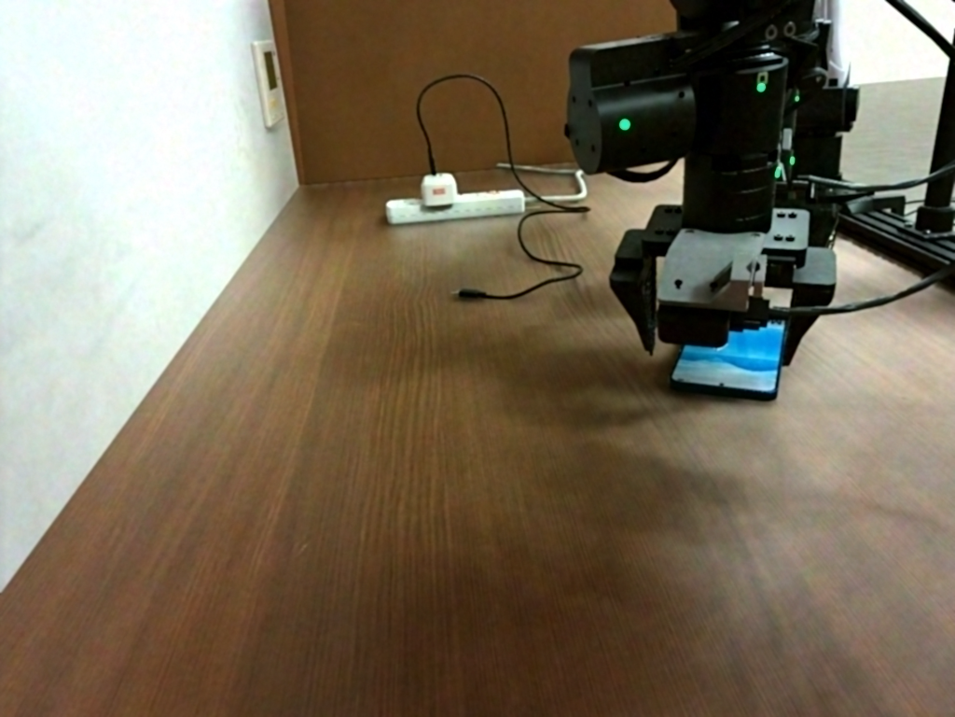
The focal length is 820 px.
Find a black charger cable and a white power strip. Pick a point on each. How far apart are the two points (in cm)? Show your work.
Black charger cable: pixel (574, 264), depth ≈ 89.7 cm
White power strip: pixel (500, 203), depth ≈ 119.4 cm
Gap in the image plane ≈ 14.3 cm
Depth gap = 119.4 - 89.7 = 29.7 cm
Total distance = sqrt(gap in the image plane^2 + depth gap^2) = sqrt(14.3^2 + 29.7^2) = 33.0 cm
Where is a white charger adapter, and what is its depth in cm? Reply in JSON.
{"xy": [446, 195], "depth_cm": 117.0}
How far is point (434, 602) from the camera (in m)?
0.409
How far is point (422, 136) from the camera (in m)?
1.544
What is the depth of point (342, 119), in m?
1.528
